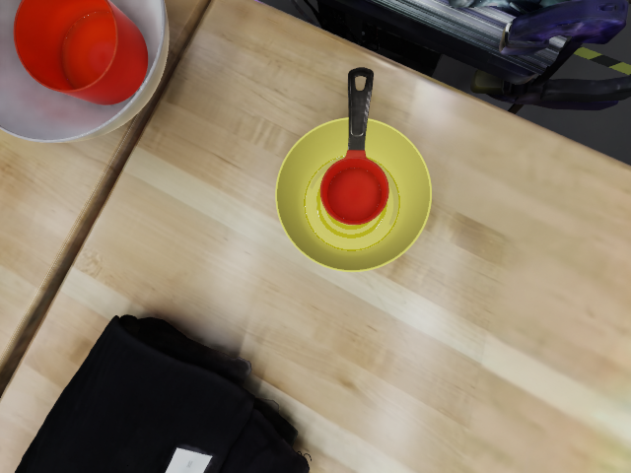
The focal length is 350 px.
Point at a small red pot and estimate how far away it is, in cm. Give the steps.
Pixel: (346, 198)
Edge pixels: (354, 68), (354, 224)
Size in the image = 224 - 68 = 156 px
Physical size ≈ 12.5 cm
Depth = focal length · physical size / size in the image = 350 · 12.5 / 156 = 28.0 cm
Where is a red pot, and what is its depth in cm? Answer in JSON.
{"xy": [45, 31], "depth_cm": 30.3}
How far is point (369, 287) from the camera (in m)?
0.308
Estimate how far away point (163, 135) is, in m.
0.337
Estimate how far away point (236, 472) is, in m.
0.278
